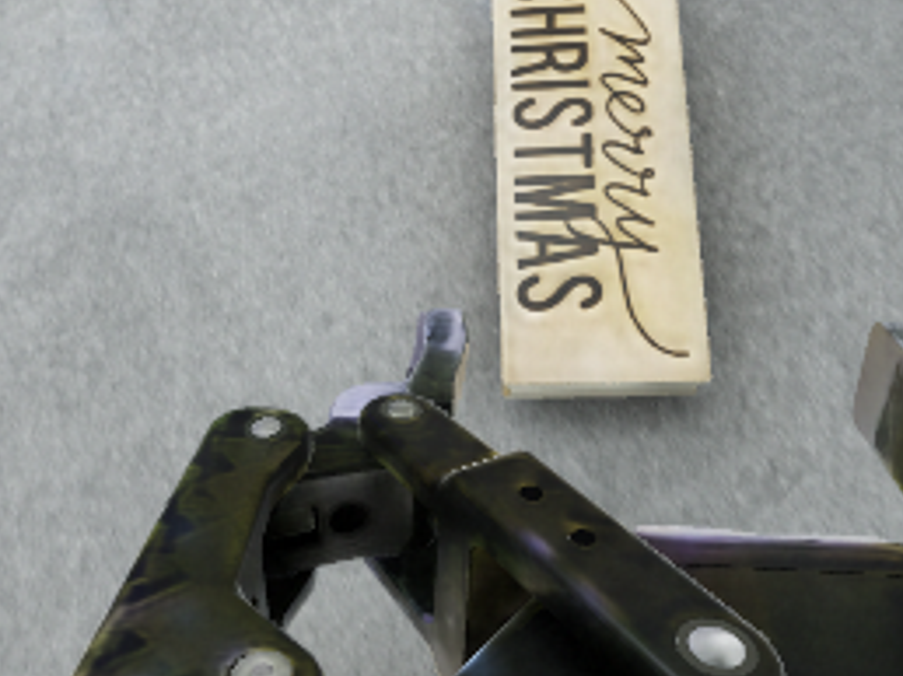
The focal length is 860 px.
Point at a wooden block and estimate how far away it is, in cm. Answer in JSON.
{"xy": [610, 99], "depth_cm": 23.1}
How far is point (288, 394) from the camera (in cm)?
24.7
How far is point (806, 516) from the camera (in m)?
0.222
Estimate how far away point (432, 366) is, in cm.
13.9
